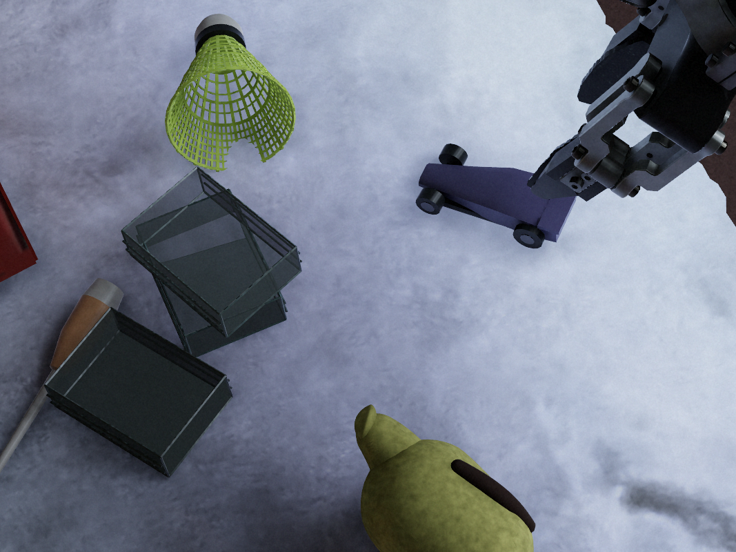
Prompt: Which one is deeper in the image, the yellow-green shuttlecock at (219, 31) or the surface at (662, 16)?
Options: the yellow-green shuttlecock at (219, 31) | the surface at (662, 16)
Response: the yellow-green shuttlecock at (219, 31)

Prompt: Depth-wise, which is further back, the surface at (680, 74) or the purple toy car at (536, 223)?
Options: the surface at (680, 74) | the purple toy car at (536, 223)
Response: the purple toy car at (536, 223)

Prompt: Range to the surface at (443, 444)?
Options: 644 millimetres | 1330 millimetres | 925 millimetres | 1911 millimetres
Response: 644 millimetres

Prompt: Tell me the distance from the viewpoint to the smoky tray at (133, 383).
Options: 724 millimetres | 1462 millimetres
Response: 724 millimetres

